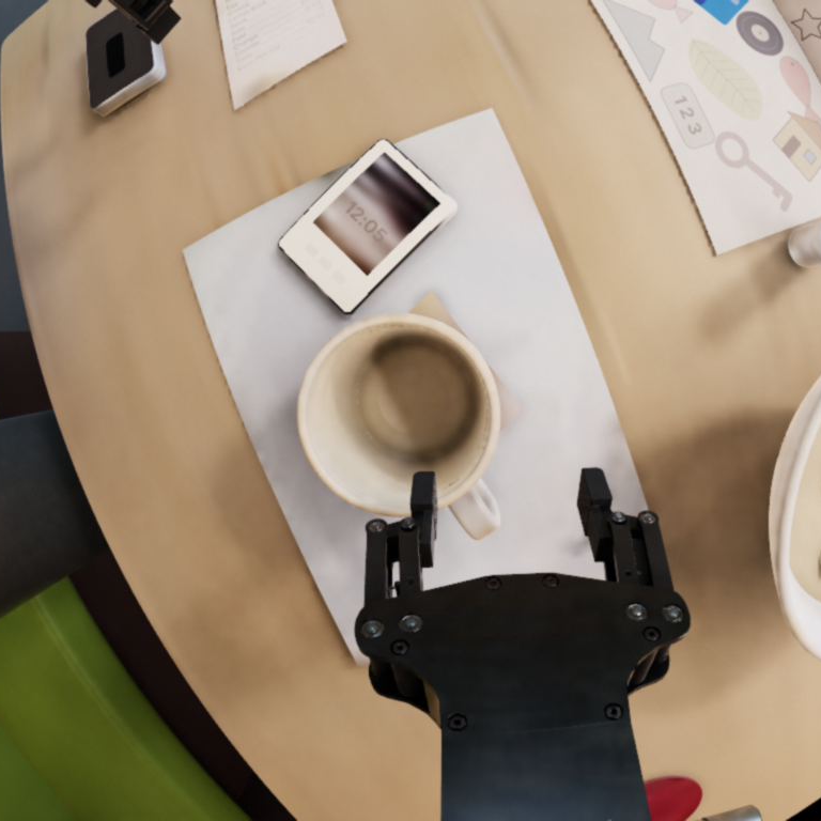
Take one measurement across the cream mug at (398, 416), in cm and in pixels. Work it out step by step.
Physical span: about 8.5 cm
Opposite edges: (398, 313), (398, 517)
Apparent span = 517 - 313 = 204 px
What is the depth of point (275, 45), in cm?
25.5
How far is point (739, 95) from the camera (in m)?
0.267
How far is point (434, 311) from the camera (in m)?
0.279
